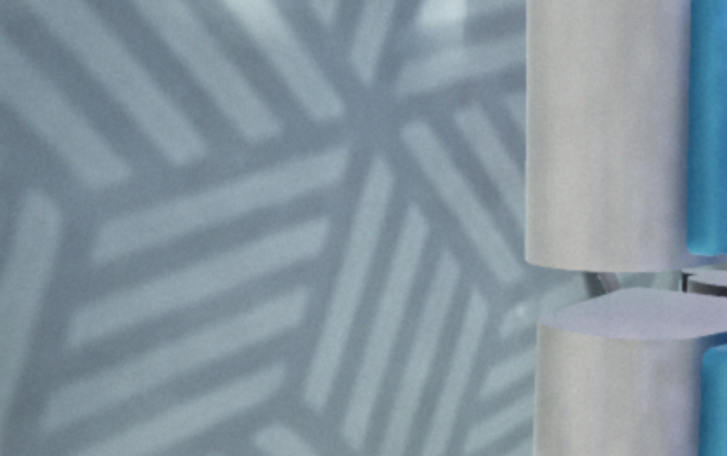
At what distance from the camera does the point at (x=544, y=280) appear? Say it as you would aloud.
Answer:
Eighteen centimetres.
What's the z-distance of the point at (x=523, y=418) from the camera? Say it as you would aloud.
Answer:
Nineteen centimetres.
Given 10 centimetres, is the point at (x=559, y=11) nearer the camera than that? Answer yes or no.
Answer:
Yes.
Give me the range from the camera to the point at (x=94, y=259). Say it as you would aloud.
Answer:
Twelve centimetres.
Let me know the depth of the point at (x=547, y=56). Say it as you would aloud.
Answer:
Seven centimetres.
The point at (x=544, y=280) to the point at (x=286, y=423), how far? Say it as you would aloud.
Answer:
Six centimetres.
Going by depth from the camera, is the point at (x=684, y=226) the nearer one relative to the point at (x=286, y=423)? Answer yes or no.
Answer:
Yes.
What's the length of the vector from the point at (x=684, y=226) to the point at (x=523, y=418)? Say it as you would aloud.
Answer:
Twelve centimetres.
